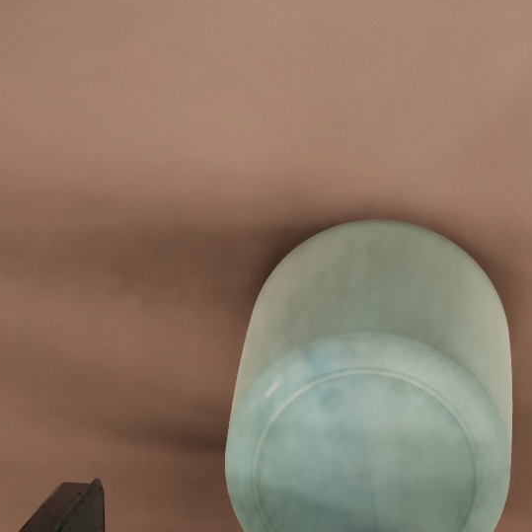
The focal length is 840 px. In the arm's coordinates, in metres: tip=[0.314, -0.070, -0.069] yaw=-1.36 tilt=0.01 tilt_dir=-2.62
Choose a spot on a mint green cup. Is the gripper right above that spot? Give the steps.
Mint green cup: pixel (357, 446)
Spot straight below the gripper: (358, 497)
Gap right in the picture ≈ -0.001 m
Gap up in the picture ≈ 0.010 m
Picture right, in the arm's axes = (cos(yaw), sin(yaw)) = (cos(-1.36), sin(-1.36)) = (0.209, -0.978)
Picture up, in the arm's axes = (-sin(yaw), cos(yaw)) = (0.978, 0.209)
Move = gap right × picture right + gap up × picture up = -0.001 × (0.209, -0.978) + 0.010 × (0.978, 0.209) = (0.010, 0.003) m
Target = tip + move = (0.314, -0.070) + (0.010, 0.003) = (0.324, -0.067) m
Length of the move = √(0.010² + 0.003²) = 0.010 m
Lined up (within 0.02 m)? 0.010 < 0.02, so yes
